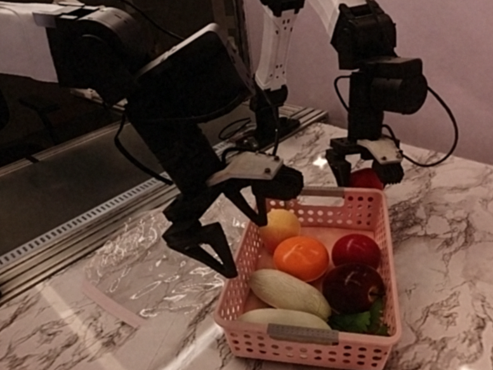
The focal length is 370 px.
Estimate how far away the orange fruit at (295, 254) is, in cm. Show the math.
True span ≈ 8.2 cm
Opposite edges: (277, 246), (327, 268)
Span in pixels = sqrt((327 - 277)^2 + (268 - 246)^2) = 55 px
Distance from the camera = focal length * true span / span in pixels = 370 * 8.2 / 55 = 55.2 cm
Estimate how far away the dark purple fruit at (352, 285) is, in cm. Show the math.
True span ≈ 6.7 cm
Opposite edges: (348, 263), (357, 313)
Span in pixels = sqrt((357 - 348)^2 + (313 - 263)^2) = 51 px
Distance from the camera = focal length * true span / span in pixels = 370 * 6.7 / 51 = 48.6 cm
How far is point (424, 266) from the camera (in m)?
0.580
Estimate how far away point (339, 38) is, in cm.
55.1
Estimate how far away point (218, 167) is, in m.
0.396
